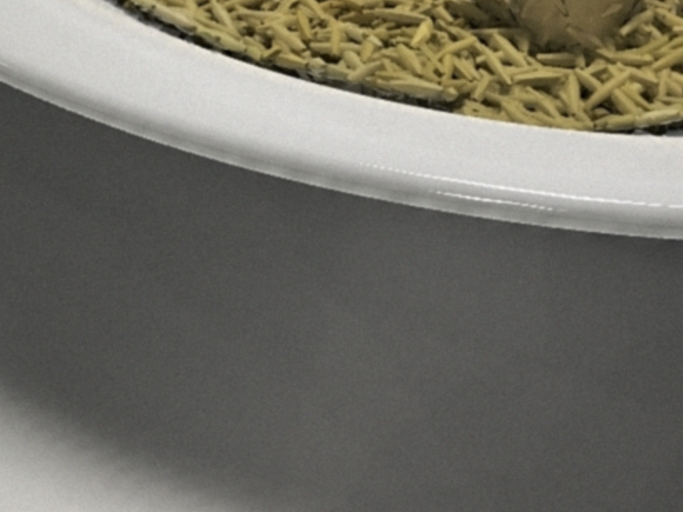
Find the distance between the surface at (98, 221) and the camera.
5.7 inches
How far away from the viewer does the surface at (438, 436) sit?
4.9 inches
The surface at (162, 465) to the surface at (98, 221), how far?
1.5 inches
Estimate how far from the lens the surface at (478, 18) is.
5.4 inches
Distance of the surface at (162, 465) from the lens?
4.8 inches
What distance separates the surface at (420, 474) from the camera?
4.8 inches
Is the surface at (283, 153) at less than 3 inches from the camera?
No
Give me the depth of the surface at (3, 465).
4.8 inches
